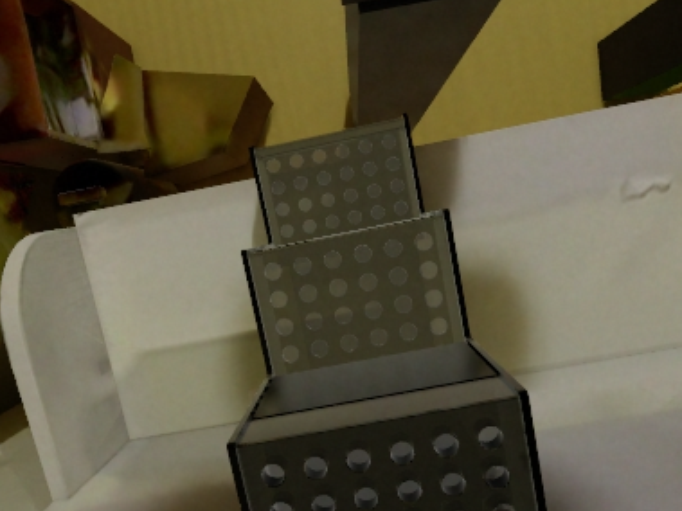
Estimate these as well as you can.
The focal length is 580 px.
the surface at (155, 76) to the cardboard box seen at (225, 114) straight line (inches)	6.4
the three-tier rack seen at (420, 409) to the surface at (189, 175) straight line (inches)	49.6
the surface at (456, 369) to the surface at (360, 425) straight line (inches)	3.3
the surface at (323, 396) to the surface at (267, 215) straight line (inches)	9.2
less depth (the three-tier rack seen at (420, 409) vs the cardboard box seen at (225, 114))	three-tier rack
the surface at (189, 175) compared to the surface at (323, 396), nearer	surface at (323, 396)
